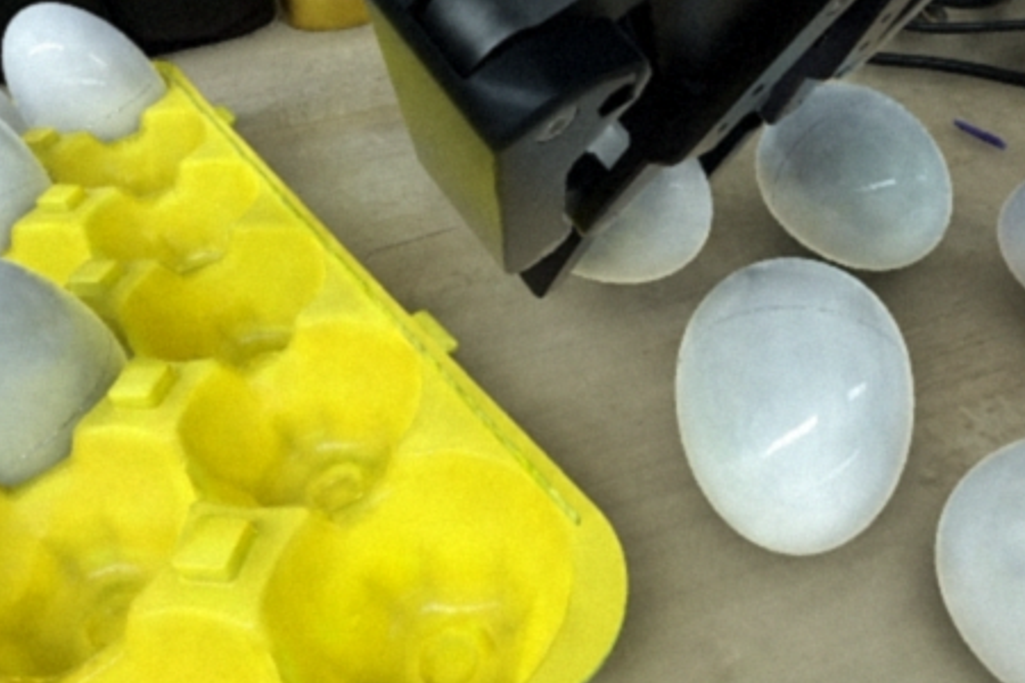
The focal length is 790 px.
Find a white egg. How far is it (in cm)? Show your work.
Position in the image: (69, 78)
Endpoints: (73, 131), (94, 16)
Apparent size = √((94 - 73)² + (131 - 16)²) = 117 px
Actual size ≈ 3.9 cm
Depth = focal length × actual size / apparent size = 790 × 3.9 / 117 = 26.3 cm
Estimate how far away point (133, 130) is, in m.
0.270
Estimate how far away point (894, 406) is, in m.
0.138
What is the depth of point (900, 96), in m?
0.310
